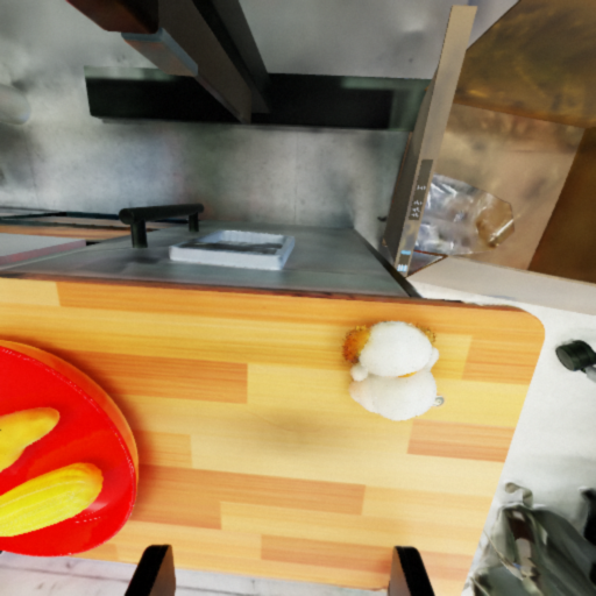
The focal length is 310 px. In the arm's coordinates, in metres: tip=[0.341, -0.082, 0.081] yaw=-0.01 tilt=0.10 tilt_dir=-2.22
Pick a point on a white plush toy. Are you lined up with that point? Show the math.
White plush toy: at (398, 366)
Where the gripper would land: (299, 383)
Gap right in the image ≈ 0.050 m
Gap up in the image ≈ 0.035 m
Image right, in the arm's axes = (cos(yaw), sin(yaw)) = (cos(-0.01), sin(-0.01)) = (1.000, -0.010)
Image up, in the arm's axes = (-sin(yaw), cos(yaw)) = (0.010, 1.000)
Move = gap right × image right + gap up × image up = 0.050 × (1.000, -0.010) + 0.035 × (0.010, 1.000) = (0.050, 0.035) m
New position = tip + move = (0.341, -0.082) + (0.050, 0.035) = (0.391, -0.047) m
Length of the move = √(0.050² + 0.035²) = 0.061 m
Lined up (within 0.02 m)? 0.061 ≥ 0.02, so no
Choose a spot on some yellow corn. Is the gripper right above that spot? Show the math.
Yellow corn: at (70, 491)
Where the gripper would land: (299, 383)
Gap right in the image ≈ -0.144 m
Gap up in the image ≈ -0.067 m
Image right, in the arm's axes = (cos(yaw), sin(yaw)) = (cos(-0.01), sin(-0.01)) = (1.000, -0.010)
Image up, in the arm's axes = (-sin(yaw), cos(yaw)) = (0.010, 1.000)
Move = gap right × image right + gap up × image up = -0.144 × (1.000, -0.010) + (-0.067) × (0.010, 1.000) = (-0.145, -0.066) m
New position = tip + move = (0.341, -0.082) + (-0.145, -0.066) = (0.196, -0.148) m
Length of the move = √((-0.145)² + (-0.066)²) = 0.159 m
Lined up (within 0.02 m)? 0.159 ≥ 0.02, so no
